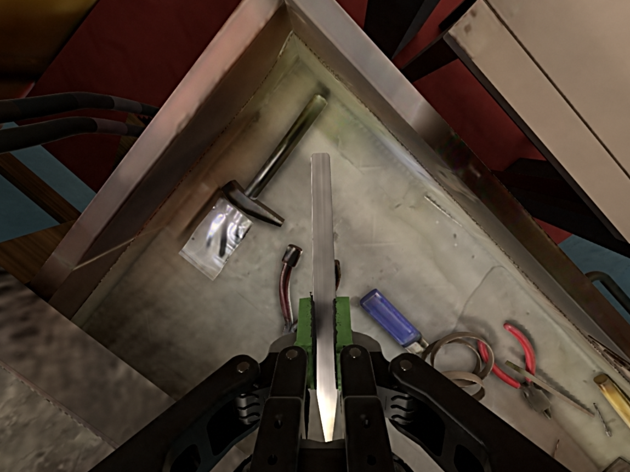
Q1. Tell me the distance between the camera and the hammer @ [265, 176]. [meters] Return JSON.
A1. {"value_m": 0.250}

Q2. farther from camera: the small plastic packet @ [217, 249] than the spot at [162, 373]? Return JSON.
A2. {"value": false}

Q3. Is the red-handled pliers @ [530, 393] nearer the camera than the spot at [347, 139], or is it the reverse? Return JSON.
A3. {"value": "spot at [347, 139]"}

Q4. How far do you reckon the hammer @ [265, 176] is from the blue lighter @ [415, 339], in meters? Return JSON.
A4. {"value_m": 0.220}

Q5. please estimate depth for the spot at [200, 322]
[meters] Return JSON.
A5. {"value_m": 0.312}

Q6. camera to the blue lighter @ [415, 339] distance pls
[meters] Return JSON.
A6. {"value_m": 0.291}

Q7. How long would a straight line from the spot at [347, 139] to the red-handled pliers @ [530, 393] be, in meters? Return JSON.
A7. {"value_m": 0.331}

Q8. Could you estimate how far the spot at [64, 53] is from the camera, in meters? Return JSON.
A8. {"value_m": 0.920}

